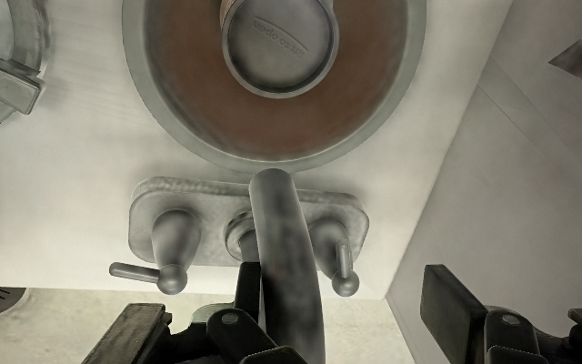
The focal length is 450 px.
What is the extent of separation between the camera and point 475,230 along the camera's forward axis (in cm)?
27.1

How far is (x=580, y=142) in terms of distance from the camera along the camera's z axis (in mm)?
205

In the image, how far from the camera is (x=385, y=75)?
27.8 centimetres

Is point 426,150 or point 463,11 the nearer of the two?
point 463,11

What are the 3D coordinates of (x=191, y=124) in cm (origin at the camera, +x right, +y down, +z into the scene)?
(-5.9, -3.4, 26.8)

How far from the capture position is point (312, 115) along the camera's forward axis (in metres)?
0.307

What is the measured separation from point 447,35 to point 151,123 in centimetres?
18.0

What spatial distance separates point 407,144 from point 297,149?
73mm

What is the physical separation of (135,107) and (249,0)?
87mm

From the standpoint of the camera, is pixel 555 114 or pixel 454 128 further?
pixel 454 128

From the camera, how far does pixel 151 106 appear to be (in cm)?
25.2

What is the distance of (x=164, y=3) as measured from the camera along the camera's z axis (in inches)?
9.89

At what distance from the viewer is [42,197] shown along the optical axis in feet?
0.896

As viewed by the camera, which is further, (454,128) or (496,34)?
(454,128)

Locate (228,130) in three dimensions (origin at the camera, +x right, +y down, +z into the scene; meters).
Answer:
(-0.040, -0.033, 0.291)

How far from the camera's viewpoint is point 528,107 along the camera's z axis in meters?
0.238

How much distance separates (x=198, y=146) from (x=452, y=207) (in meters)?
0.168
